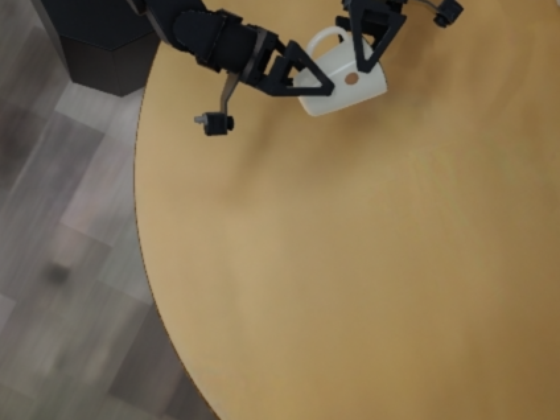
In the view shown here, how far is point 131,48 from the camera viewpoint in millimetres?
2985

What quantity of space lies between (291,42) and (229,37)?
0.072 meters

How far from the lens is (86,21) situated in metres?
2.972

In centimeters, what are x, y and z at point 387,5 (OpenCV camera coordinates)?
(12.4, -23.5, 219.5)

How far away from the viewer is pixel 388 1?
2.252 meters

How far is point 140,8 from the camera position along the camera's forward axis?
84.95 inches

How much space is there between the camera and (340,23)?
2.292 m

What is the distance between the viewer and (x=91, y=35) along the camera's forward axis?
9.728ft

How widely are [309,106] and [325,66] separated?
0.163 ft

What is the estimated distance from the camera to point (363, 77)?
7.268 feet

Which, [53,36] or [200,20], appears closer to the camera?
[200,20]

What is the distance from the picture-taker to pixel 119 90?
10.256 ft

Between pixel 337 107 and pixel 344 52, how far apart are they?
6.5 centimetres

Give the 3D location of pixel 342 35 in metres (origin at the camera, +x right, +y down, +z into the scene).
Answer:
(0.073, -0.204, 2.224)

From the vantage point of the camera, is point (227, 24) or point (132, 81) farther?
point (132, 81)

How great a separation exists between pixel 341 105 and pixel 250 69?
126 mm

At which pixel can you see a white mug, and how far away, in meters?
(350, 93), 2.220 meters
